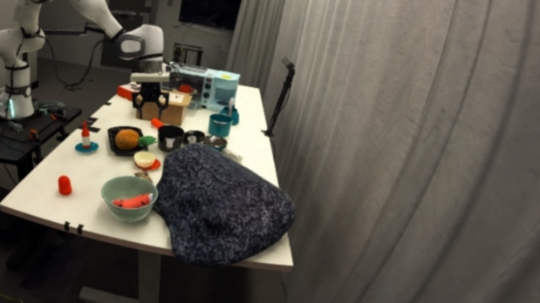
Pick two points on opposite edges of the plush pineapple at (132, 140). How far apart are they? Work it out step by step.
Real span ≈ 16.4 cm
Opposite edges: (115, 140), (155, 140)
Span in the image = 155 - 115 = 40 px
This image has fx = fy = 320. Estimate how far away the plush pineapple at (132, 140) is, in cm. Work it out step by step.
Depth = focal length · real span / span in the image = 320 · 16.4 / 40 = 131.2 cm
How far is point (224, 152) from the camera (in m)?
1.423
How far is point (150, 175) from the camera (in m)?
1.145
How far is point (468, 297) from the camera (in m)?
0.474
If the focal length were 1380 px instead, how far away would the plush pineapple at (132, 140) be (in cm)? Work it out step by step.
Depth = focal length · real span / span in the image = 1380 · 16.4 / 40 = 565.8 cm
